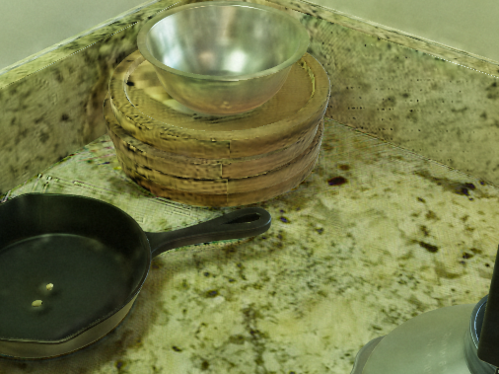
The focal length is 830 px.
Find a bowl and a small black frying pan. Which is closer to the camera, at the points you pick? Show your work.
Bowl: pixel (190, 54), depth ≈ 72.7 cm
Small black frying pan: pixel (64, 283), depth ≈ 62.1 cm
Comparison: 62.1 < 72.7
Closer: small black frying pan
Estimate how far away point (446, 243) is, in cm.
65.7
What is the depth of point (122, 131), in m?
0.690
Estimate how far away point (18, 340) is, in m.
0.538
